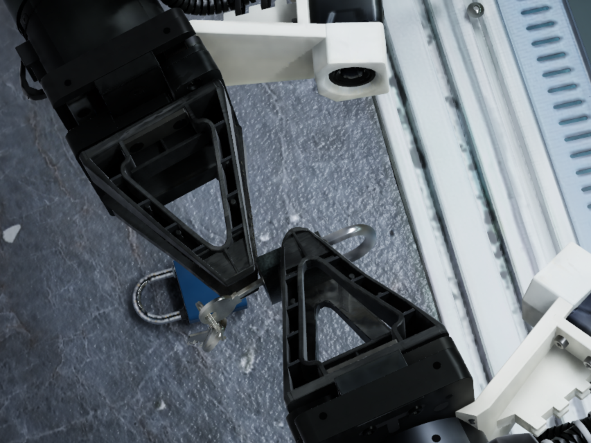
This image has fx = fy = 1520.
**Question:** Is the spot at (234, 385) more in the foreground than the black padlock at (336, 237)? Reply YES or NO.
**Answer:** NO

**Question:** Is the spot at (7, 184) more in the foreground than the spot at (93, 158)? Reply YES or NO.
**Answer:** NO

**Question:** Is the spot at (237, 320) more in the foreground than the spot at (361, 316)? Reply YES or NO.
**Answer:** NO

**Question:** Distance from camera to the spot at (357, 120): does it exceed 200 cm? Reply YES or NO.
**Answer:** NO

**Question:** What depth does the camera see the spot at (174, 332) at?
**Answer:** 85.7 cm

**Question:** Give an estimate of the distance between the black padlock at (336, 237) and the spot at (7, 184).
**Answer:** 32.9 cm

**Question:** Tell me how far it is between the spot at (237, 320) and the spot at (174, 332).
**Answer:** 3.7 cm

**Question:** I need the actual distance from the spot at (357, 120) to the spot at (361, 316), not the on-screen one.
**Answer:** 29.3 cm

